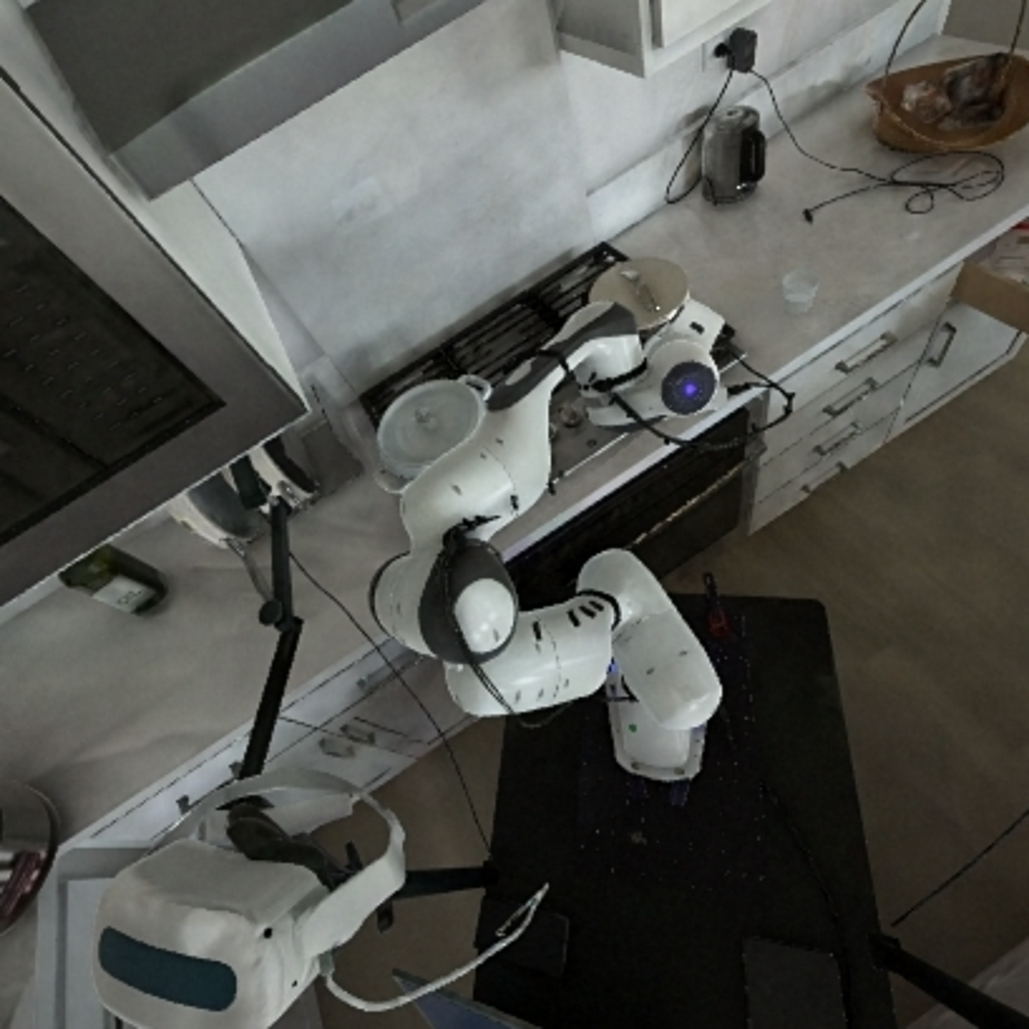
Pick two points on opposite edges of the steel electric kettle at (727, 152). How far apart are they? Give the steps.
Actual size ~ 14.8 cm
Edges: (701, 152), (764, 152)
Size in the image = 764 - 701 = 63 px
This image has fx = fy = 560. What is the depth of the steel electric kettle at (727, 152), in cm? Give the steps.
Distance from the camera = focal length * actual size / size in the image = 560 * 14.8 / 63 = 131.6 cm
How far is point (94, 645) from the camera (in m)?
1.309
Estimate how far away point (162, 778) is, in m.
1.075
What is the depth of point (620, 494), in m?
1.199
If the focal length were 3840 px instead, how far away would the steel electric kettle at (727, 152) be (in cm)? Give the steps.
Distance from the camera = focal length * actual size / size in the image = 3840 * 14.8 / 63 = 902.1 cm
